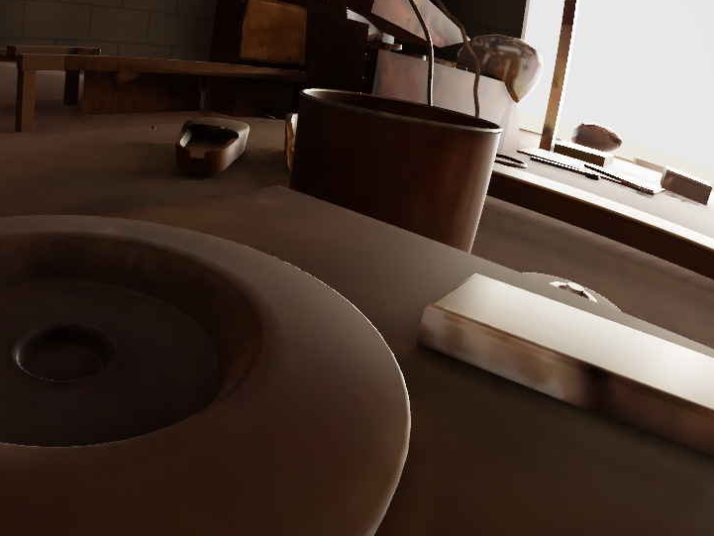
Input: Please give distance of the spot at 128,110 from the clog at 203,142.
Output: 36.2 centimetres
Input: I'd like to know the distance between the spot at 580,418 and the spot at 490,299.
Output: 3.1 centimetres
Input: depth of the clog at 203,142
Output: 70.4 centimetres
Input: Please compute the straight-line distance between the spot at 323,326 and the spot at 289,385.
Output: 1.9 centimetres
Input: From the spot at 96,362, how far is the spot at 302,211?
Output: 10.4 centimetres
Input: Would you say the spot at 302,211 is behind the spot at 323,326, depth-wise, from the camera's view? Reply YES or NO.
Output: YES
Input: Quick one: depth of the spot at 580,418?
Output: 8.8 centimetres
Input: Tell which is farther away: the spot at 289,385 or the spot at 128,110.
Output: the spot at 128,110
